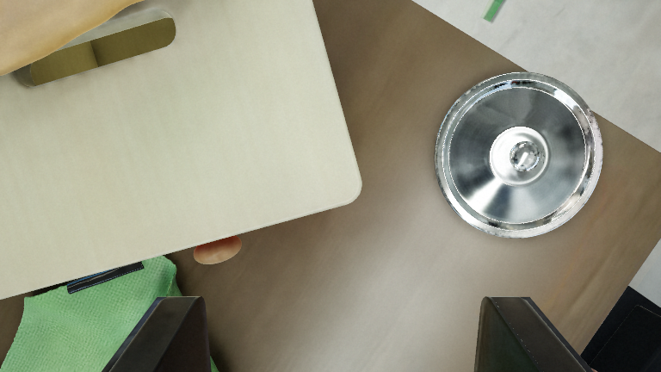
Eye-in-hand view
### 20 in — is the point at 591,39 closer than that to the camera?
No.

### Estimate the distance from the camera to the point at 596,65.
36.6 in.

### Compute the depth of the point at 396,364 in camera coordinates.
10.1 in.

### The point at 433,46 nearer to the lens than the point at 568,40?
Yes.

### Along the viewing direction, how far away is the point at 378,43?
9.6 in.

### Estimate depth: the point at 463,321.
10.0 in.

